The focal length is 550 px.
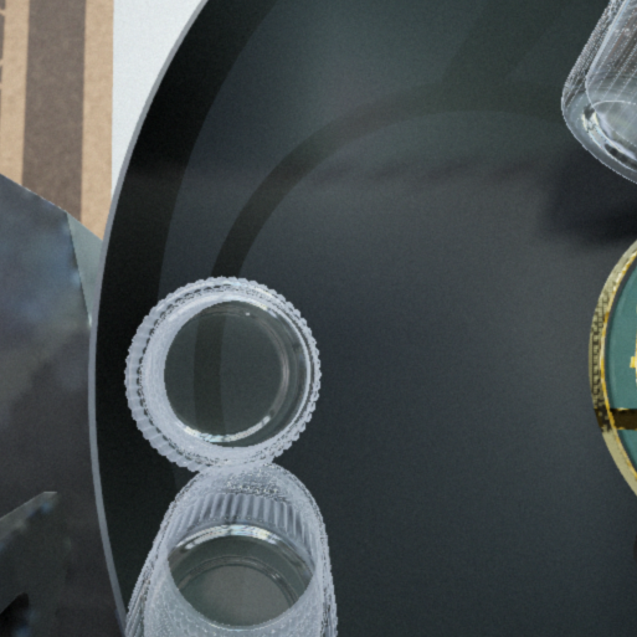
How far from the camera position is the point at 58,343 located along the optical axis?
0.47 metres

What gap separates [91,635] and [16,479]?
134 millimetres

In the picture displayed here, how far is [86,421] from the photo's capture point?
0.46 m

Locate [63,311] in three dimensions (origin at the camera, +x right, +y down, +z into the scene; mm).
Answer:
(-219, -8, 467)

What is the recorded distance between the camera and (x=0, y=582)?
75 mm

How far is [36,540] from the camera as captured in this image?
8.5 centimetres

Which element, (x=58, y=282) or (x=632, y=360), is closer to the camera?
(x=632, y=360)

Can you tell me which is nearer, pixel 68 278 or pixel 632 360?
pixel 632 360

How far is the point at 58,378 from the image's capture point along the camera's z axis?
1.517 ft

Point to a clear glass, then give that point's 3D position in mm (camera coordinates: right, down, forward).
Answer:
(219, 414), at (-34, 31, 190)

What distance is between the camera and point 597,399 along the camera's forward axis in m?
0.30

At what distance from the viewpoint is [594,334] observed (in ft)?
0.98

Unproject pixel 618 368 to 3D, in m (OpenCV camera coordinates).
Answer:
(0.156, 0.024, 0.301)

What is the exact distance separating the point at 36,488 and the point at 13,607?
1.390 feet

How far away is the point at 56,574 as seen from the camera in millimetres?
93
